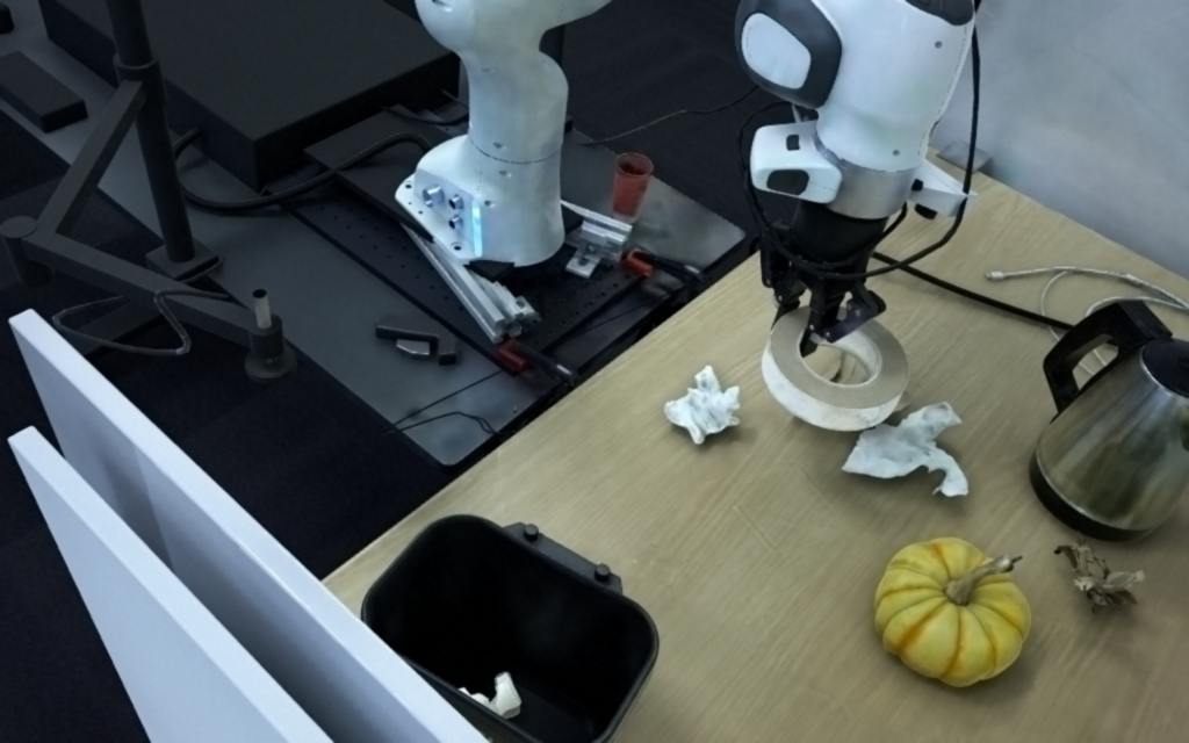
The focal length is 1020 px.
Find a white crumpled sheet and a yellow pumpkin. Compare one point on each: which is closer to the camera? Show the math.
White crumpled sheet: pixel (919, 431), depth ≈ 103.3 cm
Yellow pumpkin: pixel (960, 600), depth ≈ 86.0 cm
Depths: 86.0 < 103.3
Closer: yellow pumpkin
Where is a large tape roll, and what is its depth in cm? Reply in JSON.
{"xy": [816, 395], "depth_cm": 88.1}
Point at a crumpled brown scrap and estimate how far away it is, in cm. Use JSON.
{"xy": [1118, 584], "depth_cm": 90.2}
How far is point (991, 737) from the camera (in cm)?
84.9
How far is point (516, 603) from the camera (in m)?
0.783
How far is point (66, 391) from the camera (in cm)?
46.4
